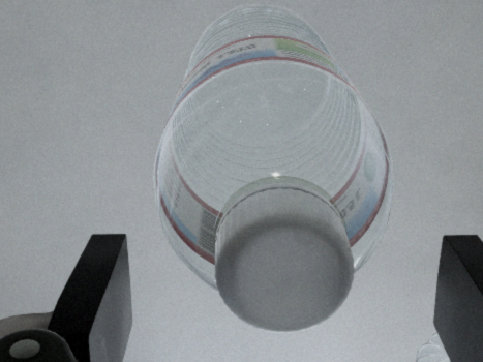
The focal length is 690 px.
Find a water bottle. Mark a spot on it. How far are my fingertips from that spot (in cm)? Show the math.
Where the fingertips would meet: at (280, 261), depth ≈ 14.8 cm
Water bottle: at (227, 119), depth ≈ 15.8 cm
Ahead = object depth - fingertip depth = 15.8 - 14.8 = 1.0 cm
Right of the fingertips ≈ -1.2 cm
Down from the fingertips ≈ -3.1 cm
Distance = √(ahead² + right² + down²) = √(1.0² + (-1.2)² + (-3.1)²) = 3.5 cm
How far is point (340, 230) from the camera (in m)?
0.137
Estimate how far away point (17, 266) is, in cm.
38.6
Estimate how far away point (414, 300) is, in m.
0.459
